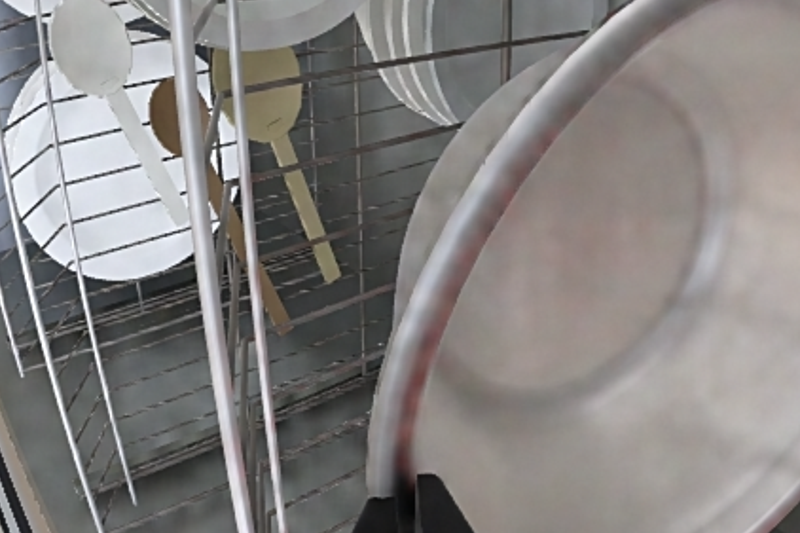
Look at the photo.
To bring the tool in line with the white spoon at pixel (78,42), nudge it left.
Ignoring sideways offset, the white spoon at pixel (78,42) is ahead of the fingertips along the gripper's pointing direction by 32.9 cm.
